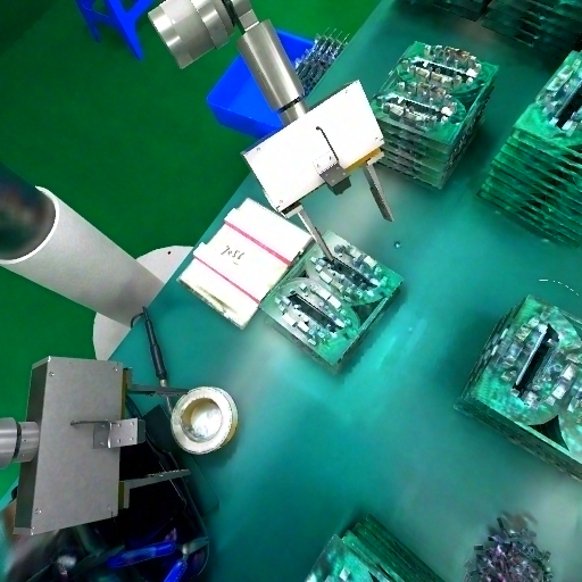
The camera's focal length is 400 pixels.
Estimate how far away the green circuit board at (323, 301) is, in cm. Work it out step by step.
Physical span ≈ 17.1 cm
Opposite edges: (296, 336), (363, 252)
Span in pixels = √((363 - 296)² + (336 - 252)²) = 107 px
Distance = focal length · physical span / span in pixels = 400 · 17.1 / 107 = 63.9 cm
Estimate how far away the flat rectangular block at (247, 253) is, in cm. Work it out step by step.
Physical span ≈ 21.0 cm
Opposite edges: (209, 305), (278, 213)
Span in pixels = √((278 - 209)² + (305 - 213)²) = 115 px
Distance = focal length · physical span / span in pixels = 400 · 21.0 / 115 = 73.0 cm
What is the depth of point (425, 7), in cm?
86.6
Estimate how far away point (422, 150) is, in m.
0.655
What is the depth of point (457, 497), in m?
0.546
